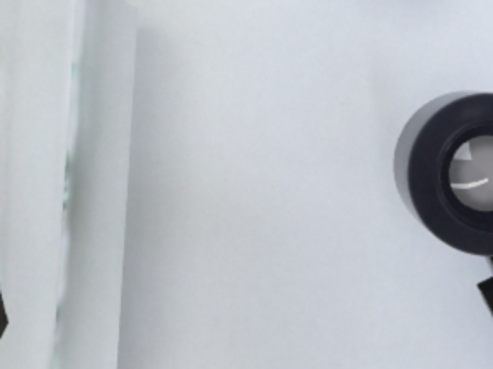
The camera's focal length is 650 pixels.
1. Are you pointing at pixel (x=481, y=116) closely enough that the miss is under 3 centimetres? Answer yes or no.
no
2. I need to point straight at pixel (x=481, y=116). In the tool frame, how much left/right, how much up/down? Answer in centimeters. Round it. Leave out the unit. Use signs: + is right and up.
4, -2
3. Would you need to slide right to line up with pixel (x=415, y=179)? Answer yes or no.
yes
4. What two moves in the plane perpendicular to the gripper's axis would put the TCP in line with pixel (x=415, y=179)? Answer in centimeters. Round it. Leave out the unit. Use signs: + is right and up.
2, -4
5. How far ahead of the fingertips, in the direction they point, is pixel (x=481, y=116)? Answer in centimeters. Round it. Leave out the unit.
10
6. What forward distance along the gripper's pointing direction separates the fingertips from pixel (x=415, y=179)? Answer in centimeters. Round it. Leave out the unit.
9
